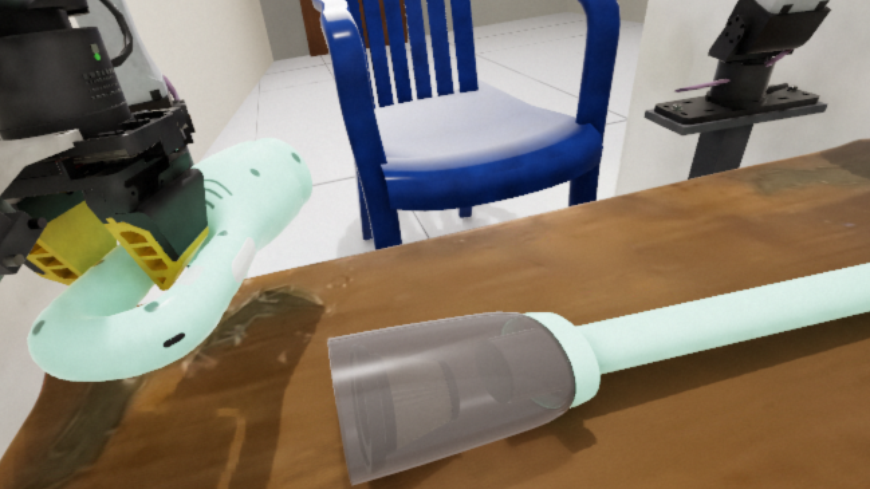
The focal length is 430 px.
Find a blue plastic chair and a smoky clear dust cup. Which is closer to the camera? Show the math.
Blue plastic chair: at (418, 172), depth ~ 61.1 cm
Smoky clear dust cup: at (473, 385), depth ~ 23.4 cm
Comparison: 23.4 < 61.1
Closer: smoky clear dust cup
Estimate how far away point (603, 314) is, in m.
0.35
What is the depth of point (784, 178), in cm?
48.6
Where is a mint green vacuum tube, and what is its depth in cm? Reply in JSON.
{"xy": [867, 288], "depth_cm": 29.5}
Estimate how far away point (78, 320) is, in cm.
18.6
